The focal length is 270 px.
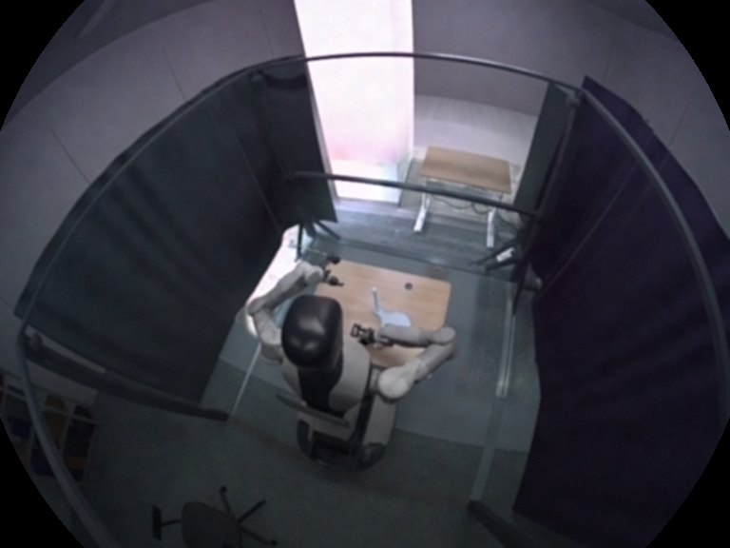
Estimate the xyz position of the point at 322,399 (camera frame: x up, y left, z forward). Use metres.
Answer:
(-0.417, 0.141, 0.828)

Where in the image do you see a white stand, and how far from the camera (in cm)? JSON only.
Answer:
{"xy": [388, 317], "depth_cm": 153.1}

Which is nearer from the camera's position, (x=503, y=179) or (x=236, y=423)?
(x=236, y=423)

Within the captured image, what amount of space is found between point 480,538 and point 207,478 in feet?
7.203

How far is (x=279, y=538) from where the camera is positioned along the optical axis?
4.166 ft

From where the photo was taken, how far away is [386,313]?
1545 millimetres

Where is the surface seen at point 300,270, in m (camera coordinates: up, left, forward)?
(0.014, 0.270, 1.114)

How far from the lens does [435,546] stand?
1.166 m

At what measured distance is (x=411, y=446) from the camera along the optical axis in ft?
5.353

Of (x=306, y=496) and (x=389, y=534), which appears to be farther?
(x=306, y=496)

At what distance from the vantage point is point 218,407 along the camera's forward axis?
188.3 cm

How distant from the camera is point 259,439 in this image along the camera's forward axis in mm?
1718

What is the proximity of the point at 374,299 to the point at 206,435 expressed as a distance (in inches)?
75.12

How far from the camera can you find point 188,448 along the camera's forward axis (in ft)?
5.486

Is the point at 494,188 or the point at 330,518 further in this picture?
the point at 494,188

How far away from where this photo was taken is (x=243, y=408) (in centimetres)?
187.5

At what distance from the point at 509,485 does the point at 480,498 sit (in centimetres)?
23.2

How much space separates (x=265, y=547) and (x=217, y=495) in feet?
1.930
